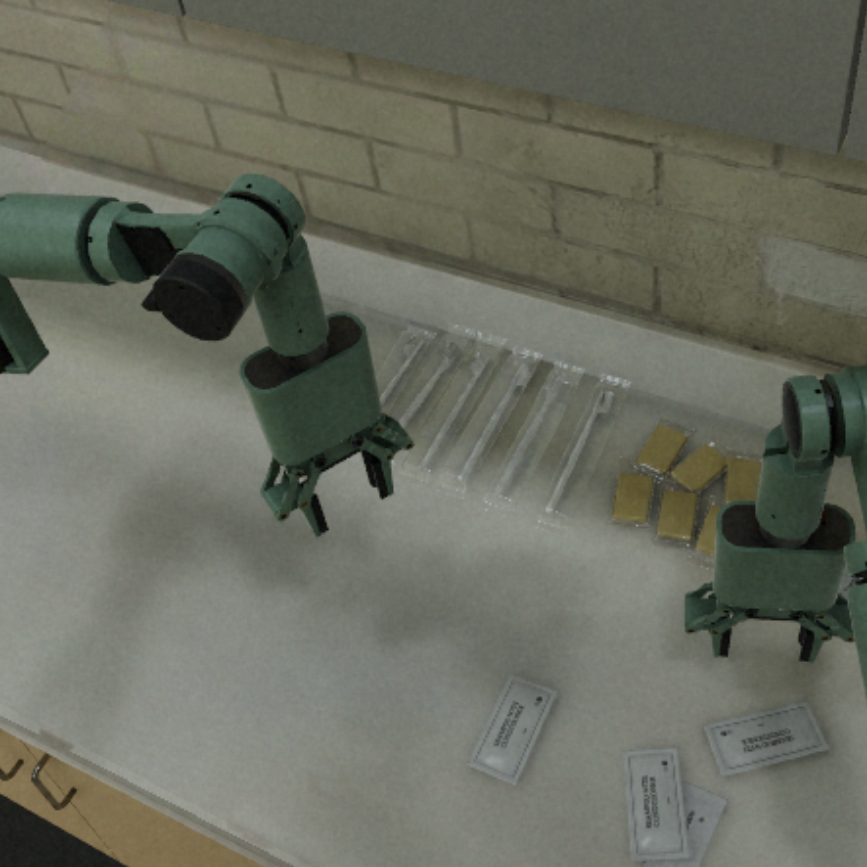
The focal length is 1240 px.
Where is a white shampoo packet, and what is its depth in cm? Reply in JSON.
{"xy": [656, 766], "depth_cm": 105.4}
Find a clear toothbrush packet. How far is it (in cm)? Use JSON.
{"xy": [478, 447], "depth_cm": 129.9}
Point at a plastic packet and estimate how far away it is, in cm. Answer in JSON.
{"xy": [705, 456], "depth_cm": 126.0}
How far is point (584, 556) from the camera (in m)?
1.209
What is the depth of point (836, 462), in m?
1.248
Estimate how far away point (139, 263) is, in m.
0.849
